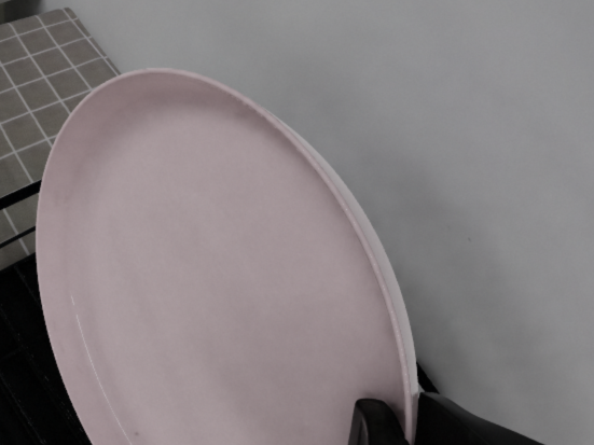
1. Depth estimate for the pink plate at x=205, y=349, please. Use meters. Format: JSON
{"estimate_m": 0.16}
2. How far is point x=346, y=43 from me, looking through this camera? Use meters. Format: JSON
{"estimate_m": 0.31}
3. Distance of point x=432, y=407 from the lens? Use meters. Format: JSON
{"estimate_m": 0.10}
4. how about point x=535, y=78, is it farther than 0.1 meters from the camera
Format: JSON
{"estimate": true}
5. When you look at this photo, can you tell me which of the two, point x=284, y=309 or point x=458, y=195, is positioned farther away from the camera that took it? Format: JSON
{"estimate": "point x=458, y=195"}
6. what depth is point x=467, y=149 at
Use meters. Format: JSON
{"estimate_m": 0.27}
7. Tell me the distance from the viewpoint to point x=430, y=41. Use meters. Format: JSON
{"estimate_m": 0.26}
